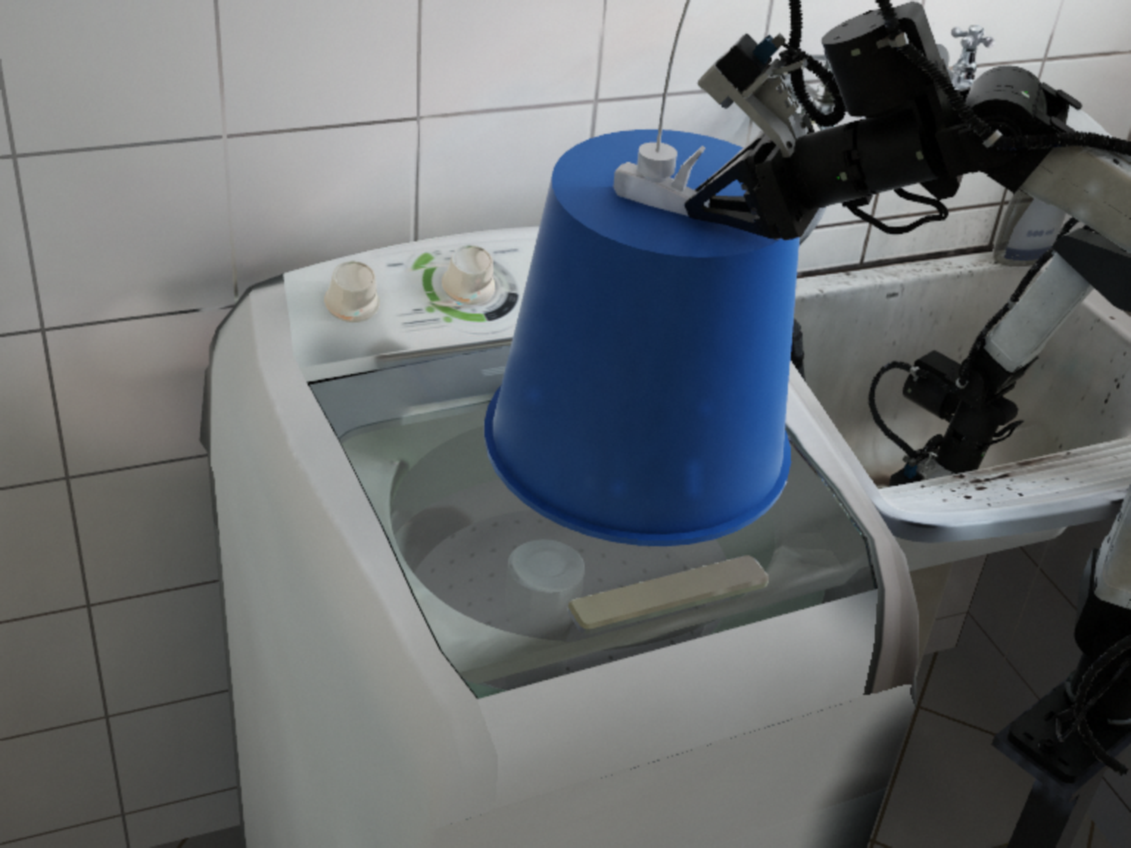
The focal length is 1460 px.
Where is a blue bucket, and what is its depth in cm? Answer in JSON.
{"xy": [641, 309], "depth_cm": 116.3}
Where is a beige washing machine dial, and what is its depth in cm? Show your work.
Pixel: (464, 271)
Edge pixels: (468, 246), (468, 304)
Apparent span = 304 − 246 = 58 px
Physical span ≈ 6.1 cm
Depth = focal length × physical span ÷ apparent span = 1460 × 6.1 ÷ 58 = 153.6 cm
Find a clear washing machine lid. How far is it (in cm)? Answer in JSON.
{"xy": [399, 436], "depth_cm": 136.3}
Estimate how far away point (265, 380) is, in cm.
140.5
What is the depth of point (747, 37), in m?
1.10
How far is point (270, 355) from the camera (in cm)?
142.6
